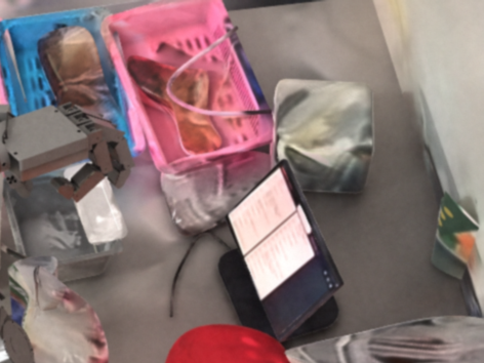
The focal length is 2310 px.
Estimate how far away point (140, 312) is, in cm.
346.0
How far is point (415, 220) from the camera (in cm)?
356.7
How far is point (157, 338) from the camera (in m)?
3.438
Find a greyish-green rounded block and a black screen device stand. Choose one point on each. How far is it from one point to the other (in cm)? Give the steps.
Greyish-green rounded block: at (311, 138), depth: about 348.5 cm
Black screen device stand: at (268, 282), depth: about 340.0 cm
Gap across the image: about 22.5 cm
Depth gap = 348.5 - 340.0 = 8.5 cm
Distance = sqrt(gap across the image^2 + depth gap^2) = sqrt(22.5^2 + 8.5^2) = 24.1 cm
